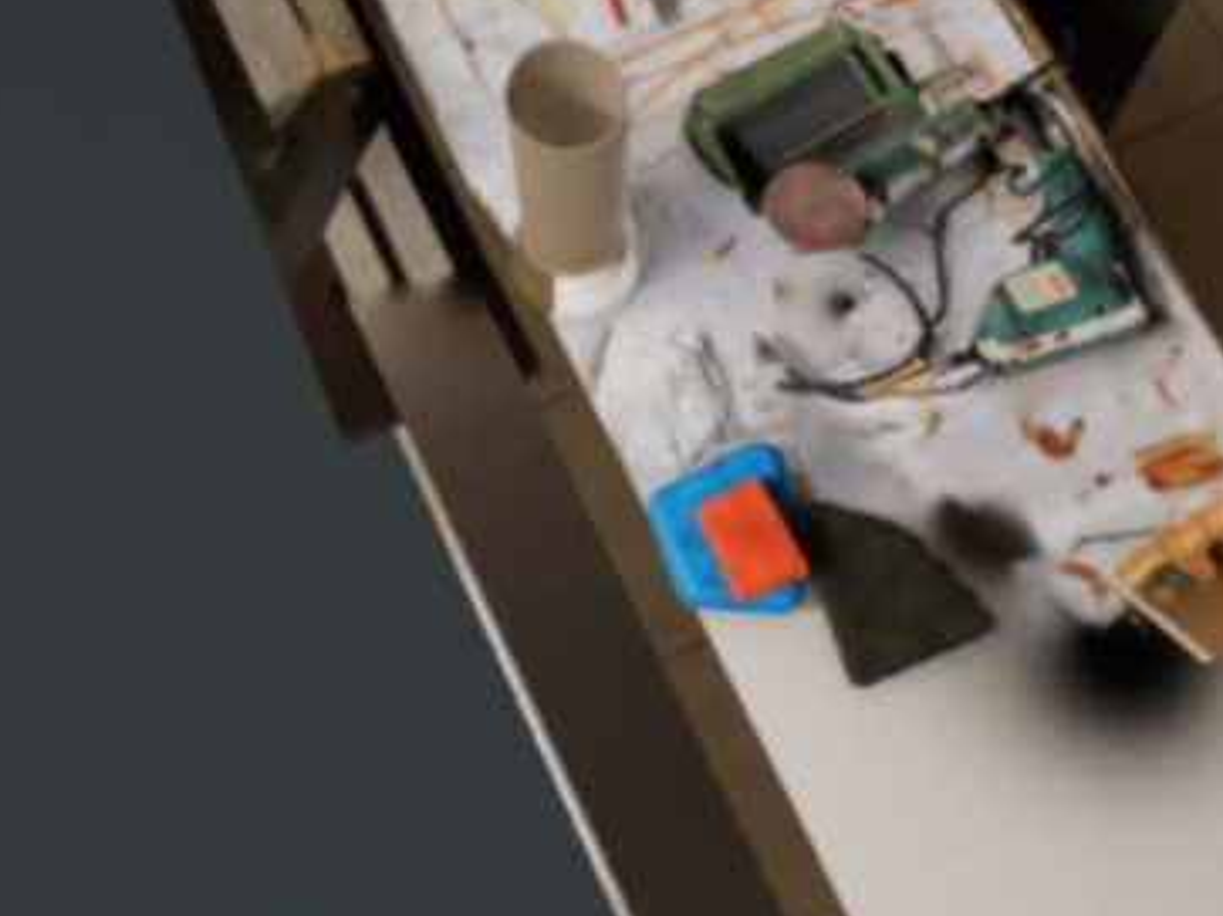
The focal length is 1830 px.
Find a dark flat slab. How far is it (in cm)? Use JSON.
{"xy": [910, 599], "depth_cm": 165.2}
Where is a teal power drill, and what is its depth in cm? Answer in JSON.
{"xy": [1032, 312], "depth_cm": 168.8}
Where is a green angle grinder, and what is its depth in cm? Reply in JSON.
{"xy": [799, 201], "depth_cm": 167.9}
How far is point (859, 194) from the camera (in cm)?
168.5
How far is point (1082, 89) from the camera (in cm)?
233.9
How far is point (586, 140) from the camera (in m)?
1.67
